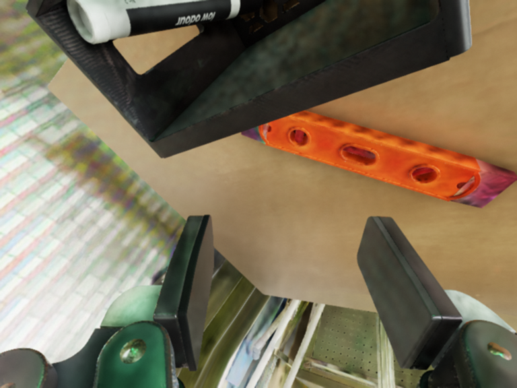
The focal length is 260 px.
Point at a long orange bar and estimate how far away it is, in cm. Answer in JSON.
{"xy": [430, 172], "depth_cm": 23.0}
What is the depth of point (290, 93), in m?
0.09
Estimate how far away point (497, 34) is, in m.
0.15
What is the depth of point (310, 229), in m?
0.38
